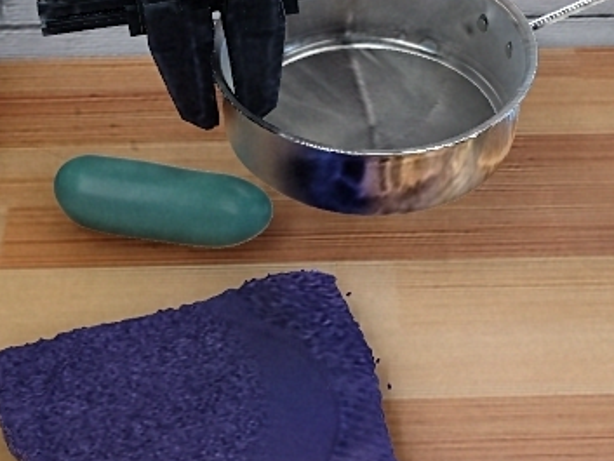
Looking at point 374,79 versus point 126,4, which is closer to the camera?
point 126,4

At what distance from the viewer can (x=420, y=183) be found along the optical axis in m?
0.59

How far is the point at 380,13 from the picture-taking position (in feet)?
2.14

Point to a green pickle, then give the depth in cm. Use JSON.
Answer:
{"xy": [159, 188], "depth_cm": 63.8}

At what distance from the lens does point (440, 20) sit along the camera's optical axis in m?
0.65

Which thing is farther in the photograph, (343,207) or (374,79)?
(374,79)

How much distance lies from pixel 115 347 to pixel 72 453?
1.74 inches

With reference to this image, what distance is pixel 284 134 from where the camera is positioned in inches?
22.68

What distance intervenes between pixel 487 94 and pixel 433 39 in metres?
0.03

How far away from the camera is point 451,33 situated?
0.65 meters

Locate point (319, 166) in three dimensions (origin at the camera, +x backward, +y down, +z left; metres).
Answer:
(-0.582, -0.018, -0.003)

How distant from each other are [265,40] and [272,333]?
0.09 meters

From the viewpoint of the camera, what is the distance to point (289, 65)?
0.65 m

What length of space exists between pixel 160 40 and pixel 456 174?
0.09 m

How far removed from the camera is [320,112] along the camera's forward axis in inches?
24.86

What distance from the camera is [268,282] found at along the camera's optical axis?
61.9 cm

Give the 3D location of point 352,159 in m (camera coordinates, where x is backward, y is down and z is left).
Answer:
(-0.577, -0.020, -0.013)
